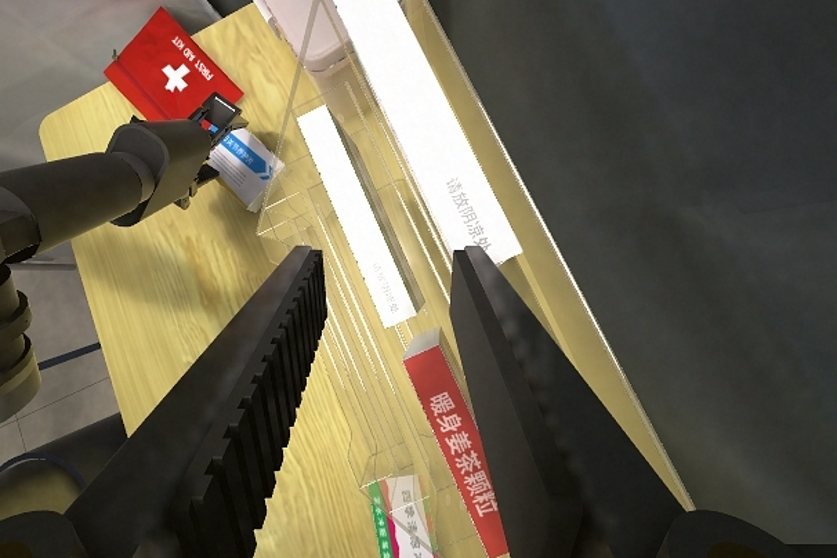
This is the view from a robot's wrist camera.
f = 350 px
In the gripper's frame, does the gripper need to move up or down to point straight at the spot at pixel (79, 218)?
down
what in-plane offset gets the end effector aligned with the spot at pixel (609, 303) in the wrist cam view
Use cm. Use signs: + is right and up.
[+20.2, -13.1]
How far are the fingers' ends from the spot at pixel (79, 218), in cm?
22.7
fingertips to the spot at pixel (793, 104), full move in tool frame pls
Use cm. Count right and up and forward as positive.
[+9.6, +4.5, +0.5]
